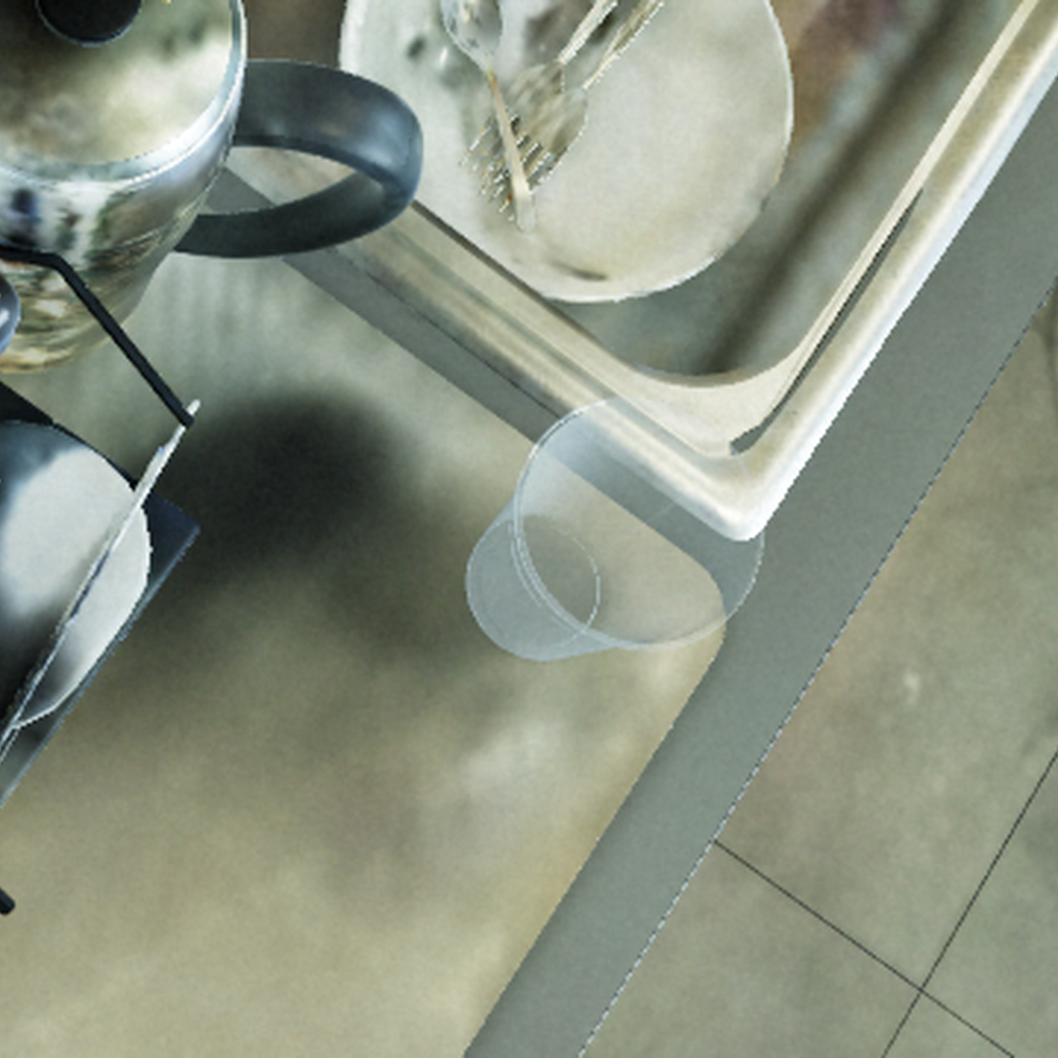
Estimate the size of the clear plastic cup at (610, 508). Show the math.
Physical span ~ 8.8 cm
Edge pixels: (601, 399), (623, 648)
Span in the image = sqrt((623 - 601)**2 + (648 - 399)**2) = 250 px
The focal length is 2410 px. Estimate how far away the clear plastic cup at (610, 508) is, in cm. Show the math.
Depth = focal length * physical span / span in the image = 2410 * 8.8 / 250 = 84.8 cm
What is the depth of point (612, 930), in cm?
92.3
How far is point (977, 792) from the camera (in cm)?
188.5
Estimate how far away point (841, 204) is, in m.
1.064
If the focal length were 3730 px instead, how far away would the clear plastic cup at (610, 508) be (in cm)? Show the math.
Depth = focal length * physical span / span in the image = 3730 * 8.8 / 250 = 131.3 cm
